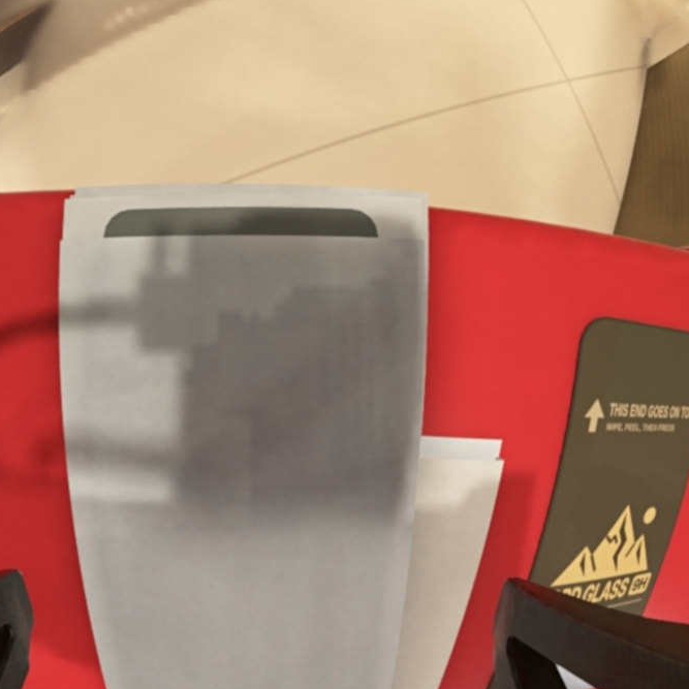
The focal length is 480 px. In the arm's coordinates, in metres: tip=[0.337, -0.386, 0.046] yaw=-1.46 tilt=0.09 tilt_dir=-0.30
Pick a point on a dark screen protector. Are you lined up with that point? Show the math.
Dark screen protector: at (582, 555)
Where the gripper would land: (255, 554)
Gap right in the image ≈ 0.105 m
Gap up in the image ≈ -0.021 m
Image right, in the arm's axes = (cos(yaw), sin(yaw)) = (cos(-1.46), sin(-1.46)) = (0.111, -0.994)
Image up, in the arm's axes = (-sin(yaw), cos(yaw)) = (0.994, 0.111)
Move = gap right × image right + gap up × image up = 0.105 × (0.111, -0.994) + (-0.021) × (0.994, 0.111) = (-0.009, -0.107) m
Target = tip + move = (0.337, -0.386) + (-0.009, -0.107) = (0.328, -0.493) m
Length of the move = √((-0.009)² + (-0.107)²) = 0.107 m
Lined up (within 0.02 m)? 0.107 ≥ 0.02, so no
